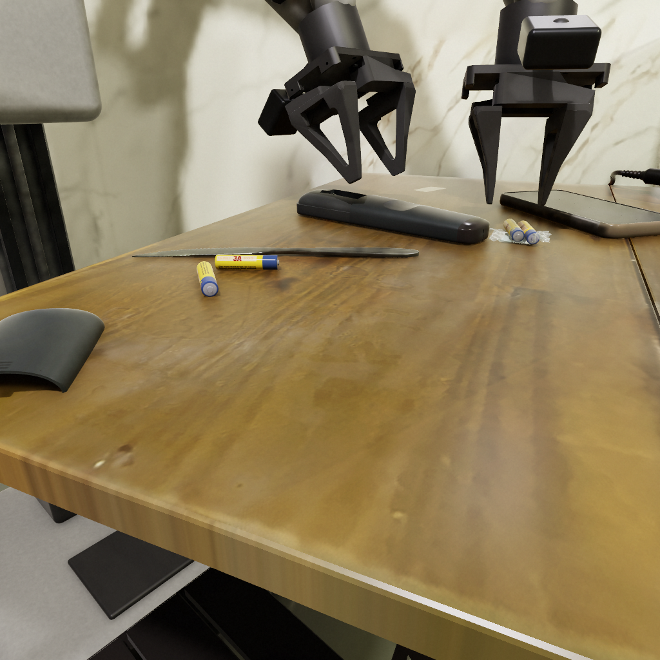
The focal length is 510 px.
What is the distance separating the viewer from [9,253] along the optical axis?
2.342 ft

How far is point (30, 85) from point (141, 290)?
0.43 m

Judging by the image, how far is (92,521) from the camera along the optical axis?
0.90 m

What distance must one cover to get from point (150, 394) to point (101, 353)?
0.167ft

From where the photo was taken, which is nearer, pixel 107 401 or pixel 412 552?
pixel 412 552

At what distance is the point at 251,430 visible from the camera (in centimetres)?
18.5

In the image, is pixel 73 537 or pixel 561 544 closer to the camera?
pixel 561 544

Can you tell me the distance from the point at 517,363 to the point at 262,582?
0.15m

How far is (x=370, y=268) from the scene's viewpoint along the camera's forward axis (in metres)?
0.36

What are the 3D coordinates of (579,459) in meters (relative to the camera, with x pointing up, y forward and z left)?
(-0.043, 0.169, -0.084)

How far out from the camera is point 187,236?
44.2 cm

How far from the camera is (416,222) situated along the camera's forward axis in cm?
43.2

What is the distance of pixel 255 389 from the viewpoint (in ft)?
0.69

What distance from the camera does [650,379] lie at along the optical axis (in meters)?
0.22

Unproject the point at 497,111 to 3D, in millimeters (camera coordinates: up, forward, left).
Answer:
(166, 385, -128)

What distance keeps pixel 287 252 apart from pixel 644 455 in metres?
0.27

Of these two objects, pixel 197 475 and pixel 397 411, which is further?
pixel 397 411
